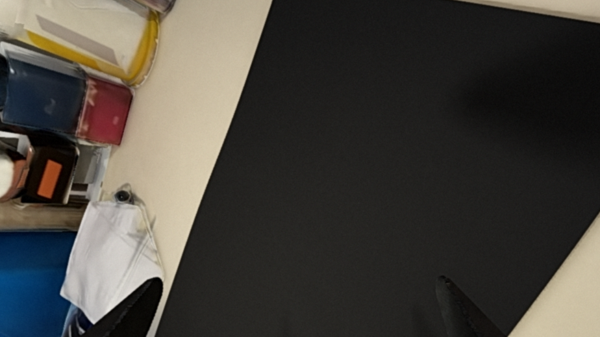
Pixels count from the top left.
how far till the fingertips are even with the black rectangular sheet at (367,173)
Use cm. Roughly is fine. Return JSON.
Answer: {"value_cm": 11}
What is the forward (approach-axis) distance from the jaw tips to the surface at (551,158) (cm)? Roughly is fine. Return JSON.
Answer: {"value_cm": 6}
Are the gripper and the black rectangular sheet at (367,173) aligned to within 3 cm? Return JSON.
Answer: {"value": false}
In this image, how far are the gripper's fingertips from the surface at (340,130) (cm)? Roughly is fine. Return JSON.
Answer: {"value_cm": 14}
